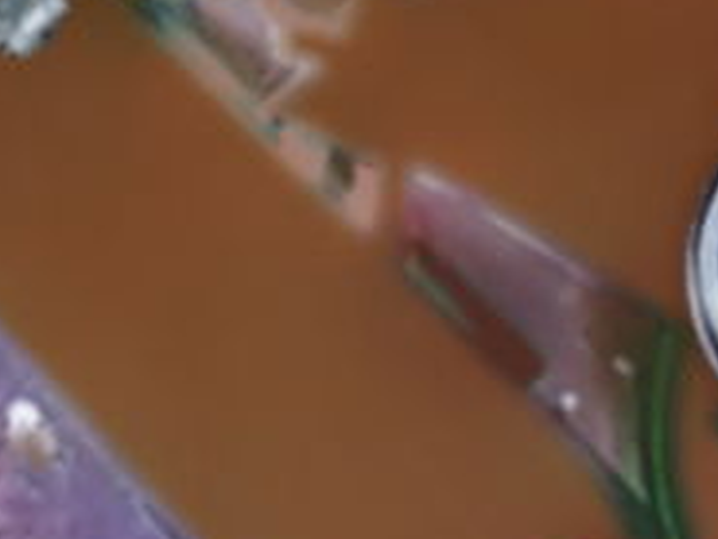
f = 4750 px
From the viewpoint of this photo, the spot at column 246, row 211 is 1.64 m away.
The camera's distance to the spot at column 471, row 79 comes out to 1.64 m.
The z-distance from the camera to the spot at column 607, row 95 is 1.63 m.
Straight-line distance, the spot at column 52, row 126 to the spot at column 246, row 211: 0.08 m.
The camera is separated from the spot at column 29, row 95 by 1.67 m.
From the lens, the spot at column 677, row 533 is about 1.55 m away.
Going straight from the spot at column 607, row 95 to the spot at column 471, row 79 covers 0.05 m.
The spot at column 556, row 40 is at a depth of 1.64 m.
